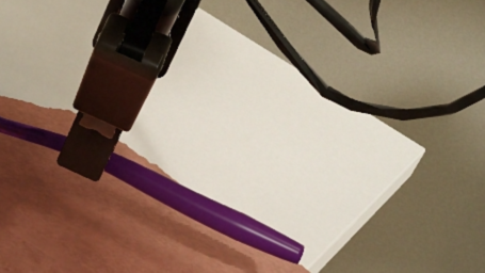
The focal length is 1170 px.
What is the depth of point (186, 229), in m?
0.59
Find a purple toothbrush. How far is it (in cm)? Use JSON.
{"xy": [279, 245], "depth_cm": 53.3}
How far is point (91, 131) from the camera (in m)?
0.53
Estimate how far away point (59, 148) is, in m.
0.54
